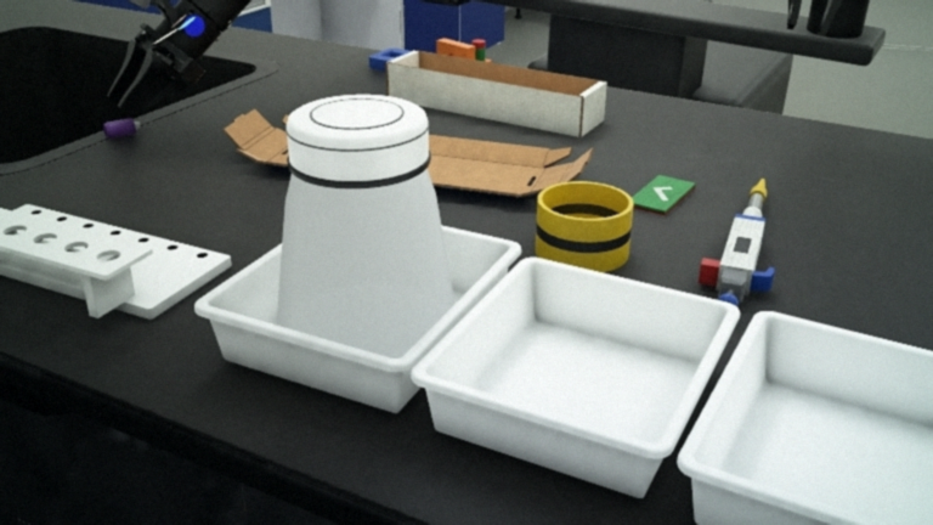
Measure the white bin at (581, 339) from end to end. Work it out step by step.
Real size: about 16.5 cm
Edge pixels: (456, 324), (696, 404)
Apparent size = sqrt((696 - 456)^2 + (404 - 324)^2) = 253 px
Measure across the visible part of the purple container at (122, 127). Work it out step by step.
Real size: about 3.9 cm
Edge pixels: (104, 131), (139, 124)
Apparent size = sqrt((139 - 104)^2 + (131 - 124)^2) = 36 px
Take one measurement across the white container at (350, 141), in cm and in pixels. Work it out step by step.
Real size: about 9.2 cm
Edge pixels: (288, 141), (428, 141)
Apparent size = 428 - 288 = 140 px
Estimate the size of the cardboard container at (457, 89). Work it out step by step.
Real size: about 27.9 cm
Edge pixels: (386, 74), (604, 111)
Apparent size = sqrt((604 - 386)^2 + (111 - 74)^2) = 221 px
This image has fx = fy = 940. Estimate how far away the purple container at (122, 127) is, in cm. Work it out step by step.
Depth = focal length * real size / apparent size = 940 * 3.9 / 36 = 101.8 cm
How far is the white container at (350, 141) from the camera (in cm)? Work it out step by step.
Depth = focal length * real size / apparent size = 940 * 9.2 / 140 = 61.8 cm
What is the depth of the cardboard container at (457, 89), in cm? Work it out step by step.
Depth = focal length * real size / apparent size = 940 * 27.9 / 221 = 118.7 cm
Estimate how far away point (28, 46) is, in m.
1.535
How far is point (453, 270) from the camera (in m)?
0.760
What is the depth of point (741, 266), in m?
0.759
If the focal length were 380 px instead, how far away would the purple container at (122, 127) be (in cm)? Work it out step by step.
Depth = focal length * real size / apparent size = 380 * 3.9 / 36 = 41.2 cm
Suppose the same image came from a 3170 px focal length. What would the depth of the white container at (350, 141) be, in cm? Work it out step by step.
Depth = focal length * real size / apparent size = 3170 * 9.2 / 140 = 208.3 cm
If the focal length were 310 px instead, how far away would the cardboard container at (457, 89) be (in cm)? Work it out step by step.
Depth = focal length * real size / apparent size = 310 * 27.9 / 221 = 39.1 cm
